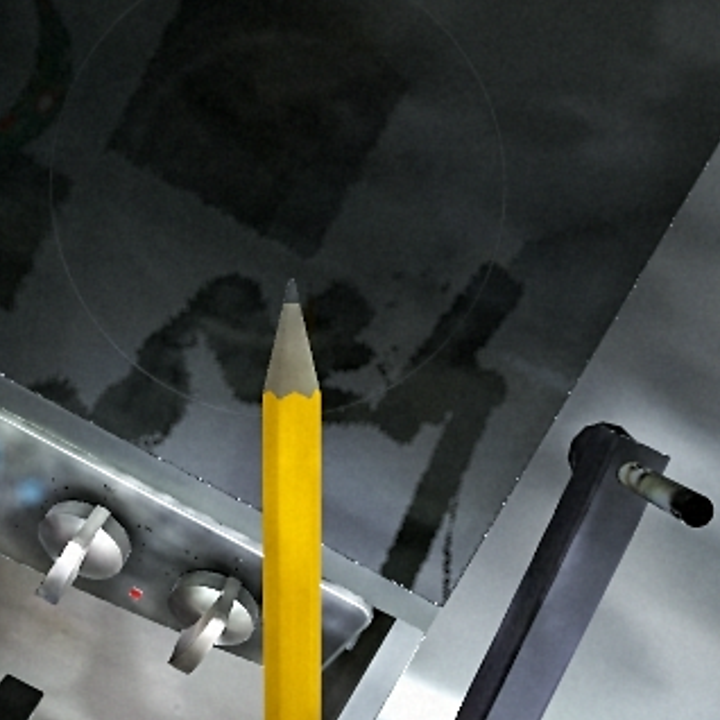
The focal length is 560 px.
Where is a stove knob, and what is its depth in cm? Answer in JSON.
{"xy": [84, 533], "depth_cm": 28.7}
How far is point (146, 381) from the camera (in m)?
0.29
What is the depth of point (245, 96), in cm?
28.2
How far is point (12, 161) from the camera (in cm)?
28.5
